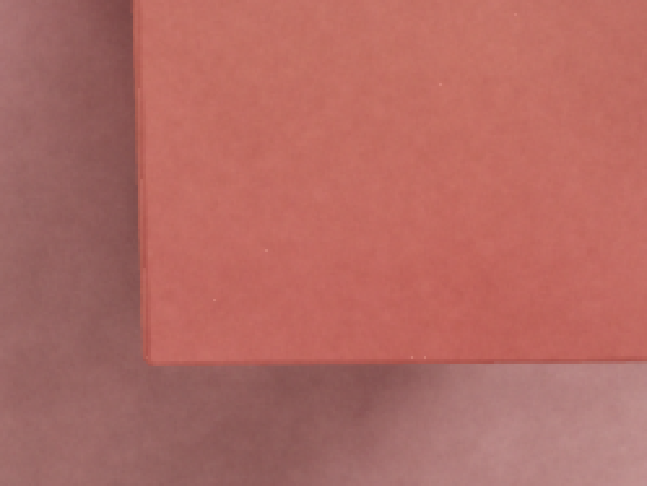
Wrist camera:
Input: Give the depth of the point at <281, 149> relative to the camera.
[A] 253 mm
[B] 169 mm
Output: B
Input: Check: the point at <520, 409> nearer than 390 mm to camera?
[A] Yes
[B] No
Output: A
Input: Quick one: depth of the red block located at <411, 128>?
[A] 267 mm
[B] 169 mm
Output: B
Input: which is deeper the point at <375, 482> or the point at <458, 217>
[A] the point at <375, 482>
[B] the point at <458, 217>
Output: A
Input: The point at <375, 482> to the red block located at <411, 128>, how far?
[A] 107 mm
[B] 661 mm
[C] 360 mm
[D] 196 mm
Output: A
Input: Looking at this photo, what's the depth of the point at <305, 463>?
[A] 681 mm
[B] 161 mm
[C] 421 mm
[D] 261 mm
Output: D
